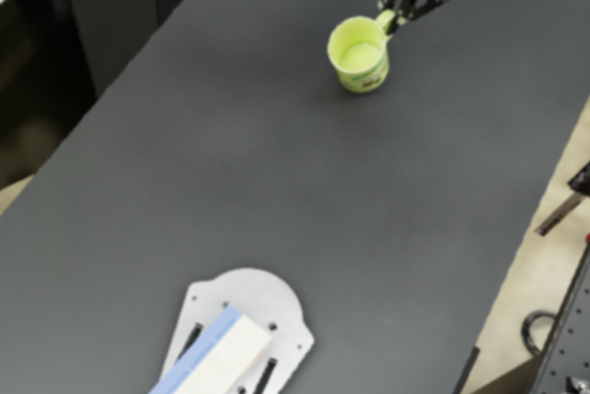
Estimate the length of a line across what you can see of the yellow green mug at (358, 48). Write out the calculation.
True size ≈ 11.3 cm
Opposite edges: (353, 91), (362, 17)
Apparent size = sqrt((362 - 353)^2 + (91 - 17)^2) = 75 px
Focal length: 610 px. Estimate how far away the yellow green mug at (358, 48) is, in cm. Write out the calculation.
Distance = focal length * true size / apparent size = 610 * 11.3 / 75 = 91.9 cm
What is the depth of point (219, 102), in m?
1.009
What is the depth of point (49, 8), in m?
1.493
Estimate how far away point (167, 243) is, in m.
0.910
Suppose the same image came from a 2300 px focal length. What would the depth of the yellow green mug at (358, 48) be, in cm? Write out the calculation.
Distance = focal length * true size / apparent size = 2300 * 11.3 / 75 = 346.5 cm
